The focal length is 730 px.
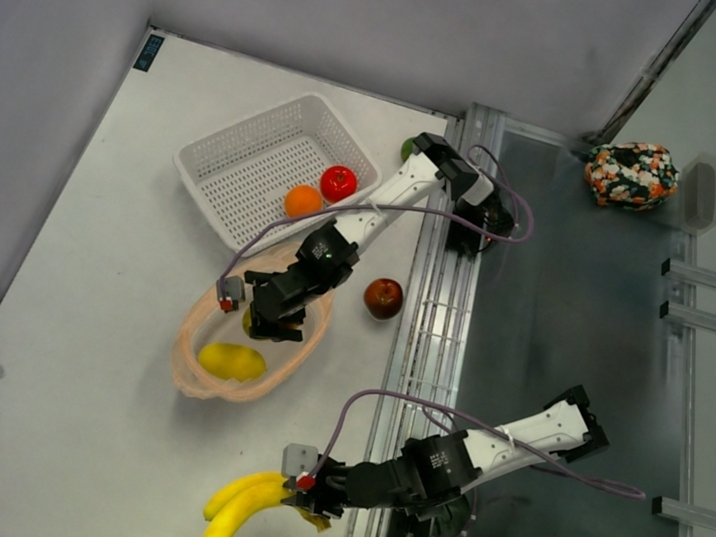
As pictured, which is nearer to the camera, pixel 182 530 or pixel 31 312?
pixel 182 530

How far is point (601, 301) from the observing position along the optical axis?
1.520 meters

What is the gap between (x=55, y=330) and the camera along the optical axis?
1310 mm

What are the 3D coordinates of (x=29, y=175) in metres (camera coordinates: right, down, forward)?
(-0.596, -0.169, 1.327)

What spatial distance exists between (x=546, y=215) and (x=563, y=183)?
10.1cm

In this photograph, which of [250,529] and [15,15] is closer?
[15,15]

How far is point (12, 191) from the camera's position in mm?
1282

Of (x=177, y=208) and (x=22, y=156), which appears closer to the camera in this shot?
(x=22, y=156)

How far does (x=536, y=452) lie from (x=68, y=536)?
0.747m

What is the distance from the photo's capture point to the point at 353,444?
4.276 feet

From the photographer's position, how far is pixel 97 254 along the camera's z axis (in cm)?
138.9

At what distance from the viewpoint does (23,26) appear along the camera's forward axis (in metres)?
1.151

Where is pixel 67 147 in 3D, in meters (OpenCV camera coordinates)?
(-0.578, -0.241, 1.454)

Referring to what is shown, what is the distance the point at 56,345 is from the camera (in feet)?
4.261

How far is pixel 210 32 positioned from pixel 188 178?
0.528 meters

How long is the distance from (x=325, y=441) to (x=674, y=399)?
702mm

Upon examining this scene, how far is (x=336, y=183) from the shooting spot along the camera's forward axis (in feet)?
4.771
